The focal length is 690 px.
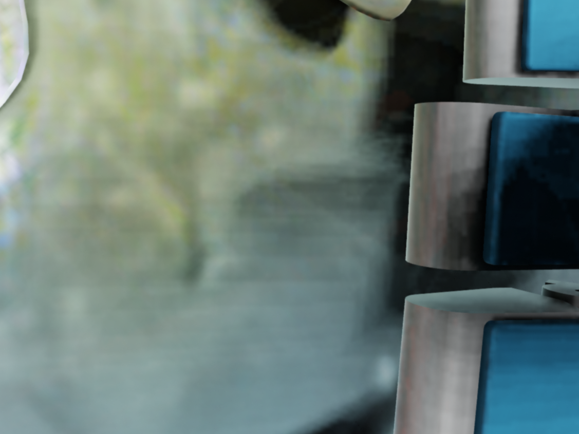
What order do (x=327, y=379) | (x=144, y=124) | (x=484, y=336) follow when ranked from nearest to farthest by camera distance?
(x=484, y=336)
(x=144, y=124)
(x=327, y=379)

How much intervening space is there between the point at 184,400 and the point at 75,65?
0.063m

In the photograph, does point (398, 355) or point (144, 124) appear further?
point (398, 355)

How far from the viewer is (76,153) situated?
0.116 metres

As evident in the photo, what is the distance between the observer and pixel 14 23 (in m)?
0.104

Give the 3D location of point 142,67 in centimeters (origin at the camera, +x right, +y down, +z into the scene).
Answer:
(-2.5, -2.6, 11.9)

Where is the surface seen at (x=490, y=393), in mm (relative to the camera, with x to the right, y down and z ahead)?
(28, 25, 98)

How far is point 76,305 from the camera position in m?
0.119

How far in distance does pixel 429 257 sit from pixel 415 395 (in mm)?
20

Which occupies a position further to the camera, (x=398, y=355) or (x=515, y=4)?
(x=398, y=355)

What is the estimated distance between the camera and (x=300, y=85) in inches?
5.17

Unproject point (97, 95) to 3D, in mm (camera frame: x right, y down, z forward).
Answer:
(-32, -20, 116)

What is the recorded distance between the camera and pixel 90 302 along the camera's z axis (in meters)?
0.120

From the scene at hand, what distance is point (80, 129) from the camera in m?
0.116

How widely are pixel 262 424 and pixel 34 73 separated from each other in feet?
0.255

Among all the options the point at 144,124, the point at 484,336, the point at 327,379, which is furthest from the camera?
the point at 327,379

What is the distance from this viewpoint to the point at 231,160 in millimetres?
127

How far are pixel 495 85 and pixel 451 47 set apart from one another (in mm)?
14

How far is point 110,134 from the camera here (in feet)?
0.387

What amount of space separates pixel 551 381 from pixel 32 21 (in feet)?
0.319

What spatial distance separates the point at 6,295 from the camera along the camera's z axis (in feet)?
0.375

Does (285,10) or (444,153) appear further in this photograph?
(285,10)
